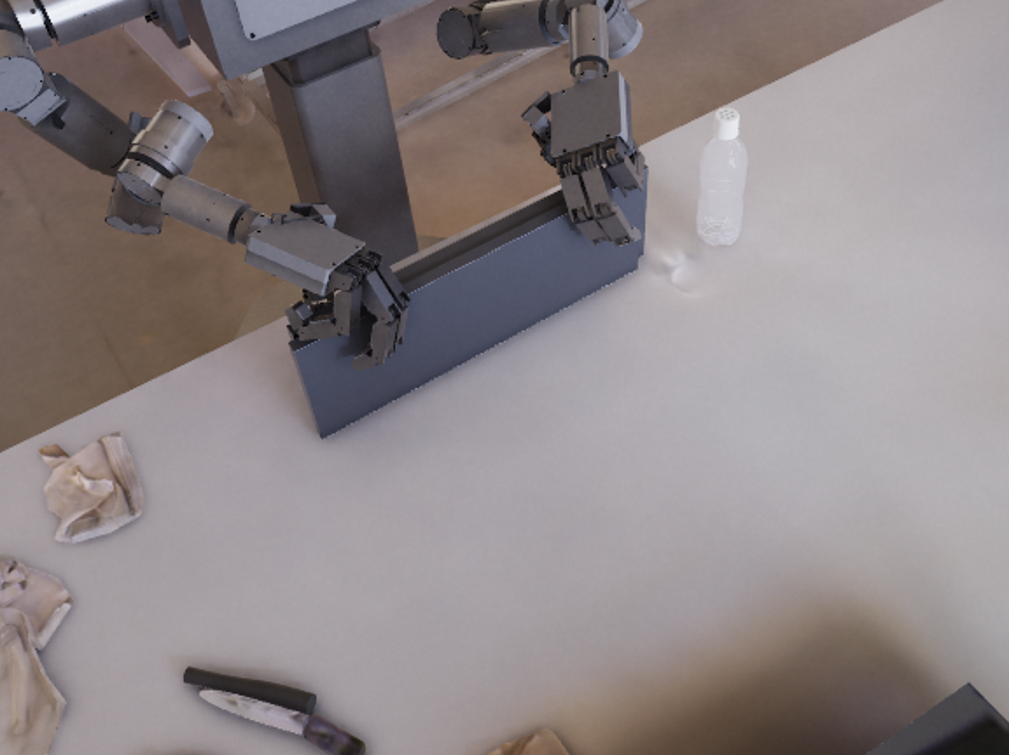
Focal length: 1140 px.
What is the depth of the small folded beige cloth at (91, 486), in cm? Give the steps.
Actual size ≈ 11.3 cm
Endpoints: (45, 497), (137, 476)
Size in the image = √((137 − 45)² + (497 − 476)²) = 94 px
Depth = focal length × actual size ÷ size in the image = 1140 × 11.3 ÷ 94 = 137.0 cm
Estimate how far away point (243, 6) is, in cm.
140.1
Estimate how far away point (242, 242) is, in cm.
128.7
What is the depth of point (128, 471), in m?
1.41
